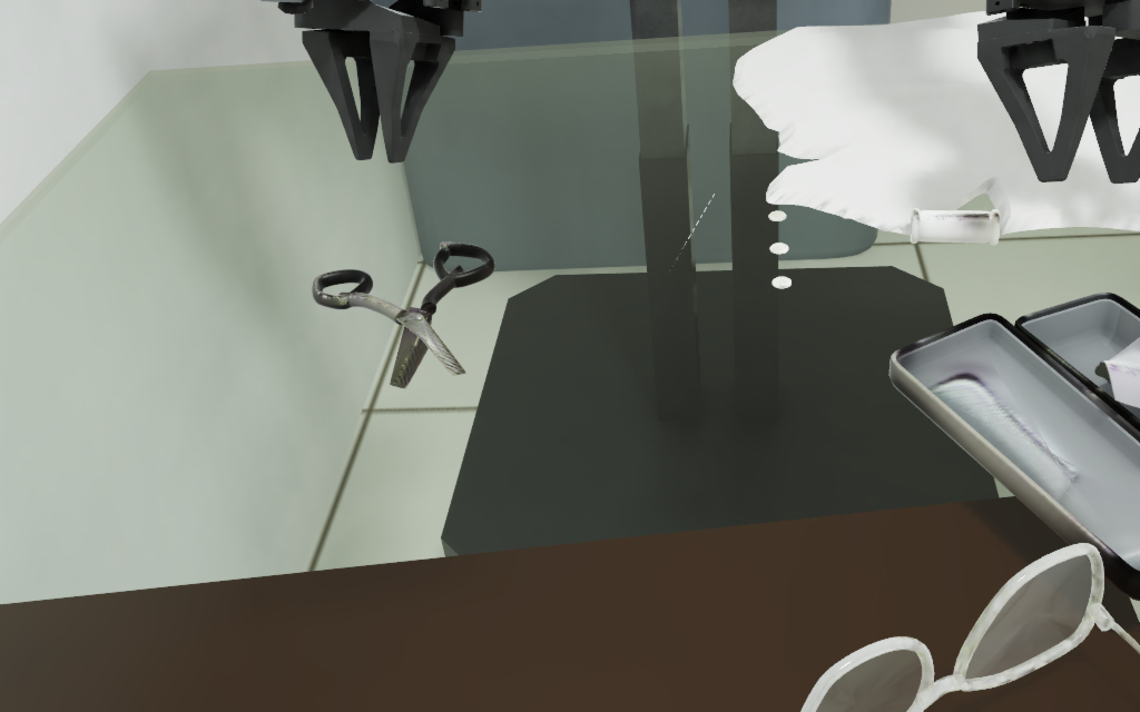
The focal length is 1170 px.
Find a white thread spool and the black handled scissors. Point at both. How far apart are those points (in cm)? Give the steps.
White thread spool: pixel (937, 225), depth ~ 69.6 cm
Black handled scissors: pixel (416, 324), depth ~ 68.5 cm
Difference in the image plane ~ 31.5 cm
Depth difference = 69.6 - 68.5 = 1.1 cm
Straight-line distance = sqrt(difference in the image plane**2 + depth difference**2) = sqrt(31.5**2 + 1.1**2) = 31.5 cm
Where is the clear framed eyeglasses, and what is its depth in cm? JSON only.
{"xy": [1016, 641], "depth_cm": 44.2}
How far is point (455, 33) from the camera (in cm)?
68.2
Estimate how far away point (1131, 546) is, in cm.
47.9
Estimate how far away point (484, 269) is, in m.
0.72
